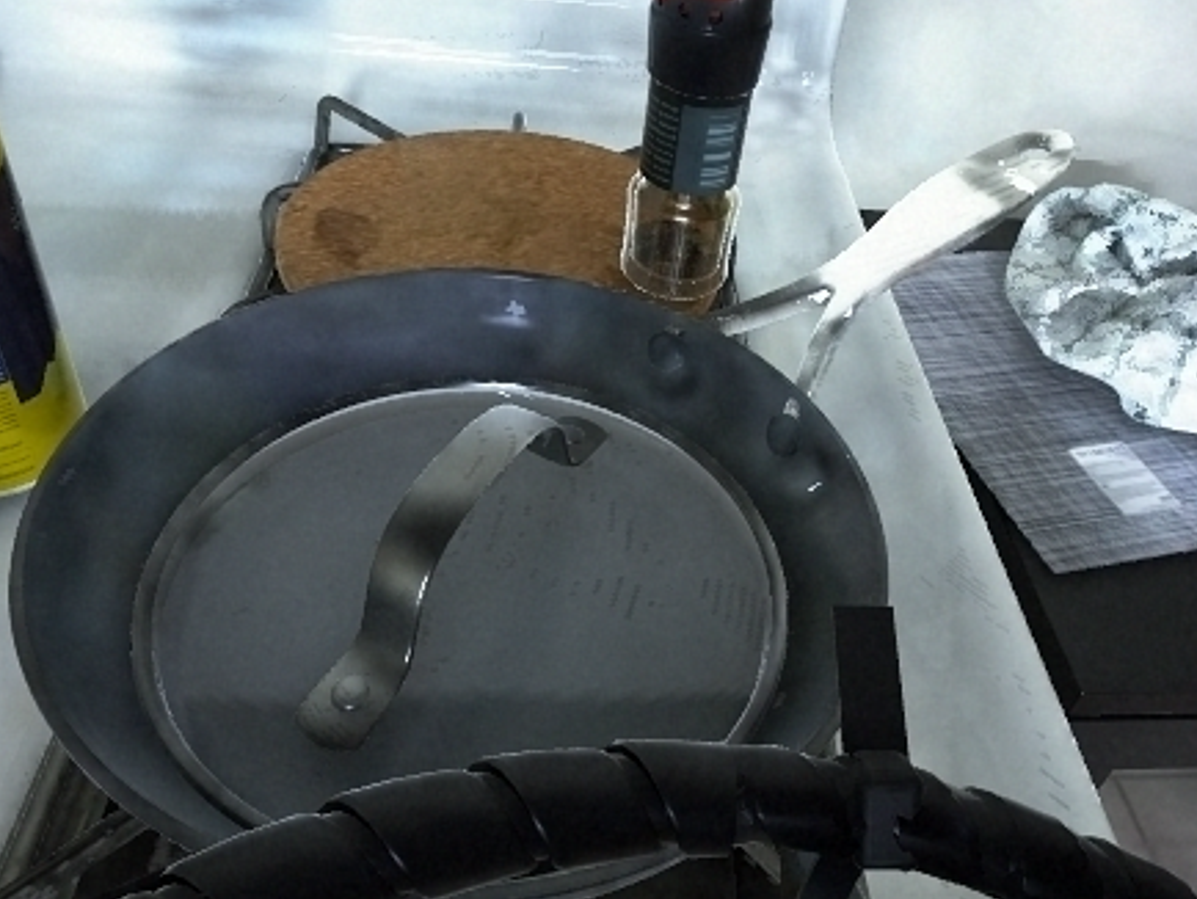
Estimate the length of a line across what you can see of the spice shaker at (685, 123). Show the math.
Actual span ≈ 3.5 cm
Edges: (645, 116), (744, 133)
Span in the image = √((744 − 645)² + (133 − 116)²) = 100 px
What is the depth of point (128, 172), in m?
0.52
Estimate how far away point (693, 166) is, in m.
0.36
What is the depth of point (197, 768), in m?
0.22
